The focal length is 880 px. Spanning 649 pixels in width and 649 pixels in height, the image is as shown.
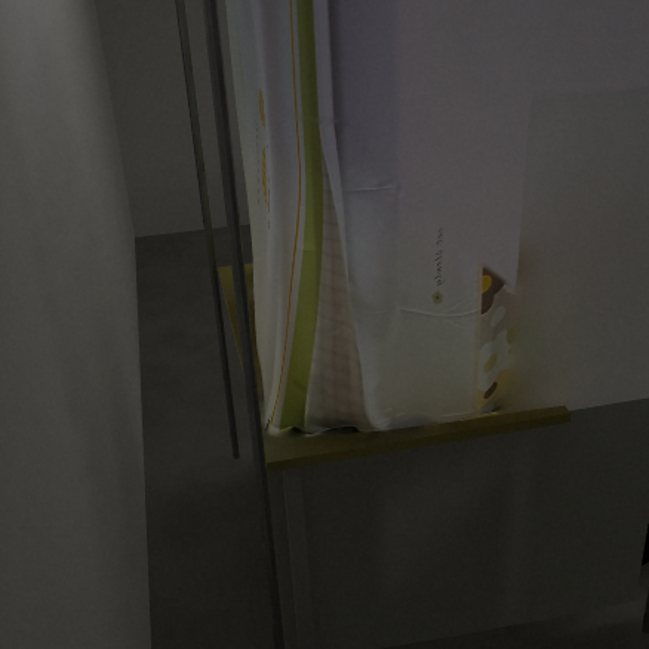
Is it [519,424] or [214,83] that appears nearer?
[214,83]

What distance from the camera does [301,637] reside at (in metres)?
2.170

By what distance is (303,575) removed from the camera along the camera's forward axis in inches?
81.89

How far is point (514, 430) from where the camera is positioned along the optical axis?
6.356ft

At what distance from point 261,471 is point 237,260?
1.558ft

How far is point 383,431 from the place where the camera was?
6.305 feet

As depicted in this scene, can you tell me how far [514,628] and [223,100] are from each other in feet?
5.271

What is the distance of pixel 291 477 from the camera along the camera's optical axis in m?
1.946

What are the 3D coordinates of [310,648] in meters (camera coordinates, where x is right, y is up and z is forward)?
(-0.036, -0.821, 2.192)

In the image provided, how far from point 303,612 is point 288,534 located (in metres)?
0.239

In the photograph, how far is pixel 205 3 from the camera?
4.616ft

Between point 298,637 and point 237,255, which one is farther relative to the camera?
point 298,637

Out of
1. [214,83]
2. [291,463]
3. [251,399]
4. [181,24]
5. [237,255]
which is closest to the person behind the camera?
[214,83]

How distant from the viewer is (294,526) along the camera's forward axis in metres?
2.009

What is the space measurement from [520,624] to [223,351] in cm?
128.0

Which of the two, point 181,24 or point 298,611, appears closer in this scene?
point 298,611

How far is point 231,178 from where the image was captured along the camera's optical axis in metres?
1.536

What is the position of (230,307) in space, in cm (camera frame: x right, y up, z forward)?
(-26.9, 4.7, 252.5)

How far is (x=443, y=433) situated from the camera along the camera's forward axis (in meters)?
1.904

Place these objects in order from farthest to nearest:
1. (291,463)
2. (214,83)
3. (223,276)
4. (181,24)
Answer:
1. (223,276)
2. (181,24)
3. (291,463)
4. (214,83)

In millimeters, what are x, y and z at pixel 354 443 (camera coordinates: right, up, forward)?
(65, -258, 1887)

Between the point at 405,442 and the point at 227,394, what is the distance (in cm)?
122.4
